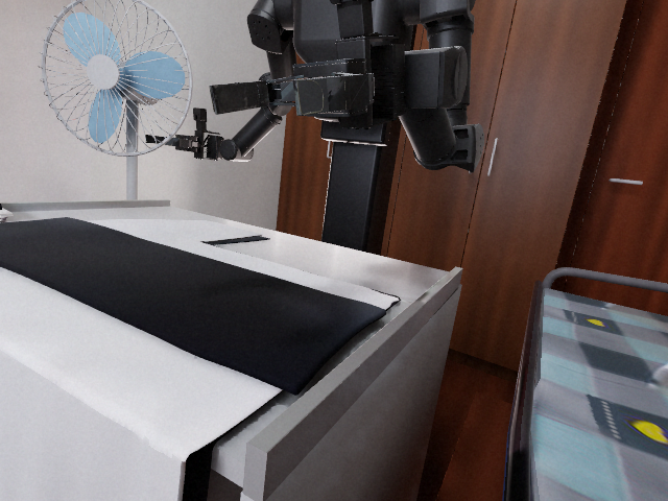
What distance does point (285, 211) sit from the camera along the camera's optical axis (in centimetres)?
229.7

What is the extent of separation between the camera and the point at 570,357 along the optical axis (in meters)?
0.619

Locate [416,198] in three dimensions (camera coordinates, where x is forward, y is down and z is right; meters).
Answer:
(1.864, -0.264, 0.424)

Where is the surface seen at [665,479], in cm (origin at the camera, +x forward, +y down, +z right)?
(36.6, 23.0, 33.2)

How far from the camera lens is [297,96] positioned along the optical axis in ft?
0.939

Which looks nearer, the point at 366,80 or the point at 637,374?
the point at 366,80

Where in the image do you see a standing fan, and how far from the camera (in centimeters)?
(118,86), 98.8 centimeters

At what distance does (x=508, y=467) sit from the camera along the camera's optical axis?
356mm

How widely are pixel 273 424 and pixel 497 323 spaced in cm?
175.3

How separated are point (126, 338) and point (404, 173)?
1.732 meters

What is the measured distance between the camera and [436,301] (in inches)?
19.76

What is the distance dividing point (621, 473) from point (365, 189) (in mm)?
787

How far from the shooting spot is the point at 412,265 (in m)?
0.711

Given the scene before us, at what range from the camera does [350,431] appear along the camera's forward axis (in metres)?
0.306

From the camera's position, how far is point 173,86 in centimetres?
101.2

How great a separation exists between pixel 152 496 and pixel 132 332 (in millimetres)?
144

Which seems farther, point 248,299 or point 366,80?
point 248,299

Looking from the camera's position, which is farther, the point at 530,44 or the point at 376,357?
the point at 530,44
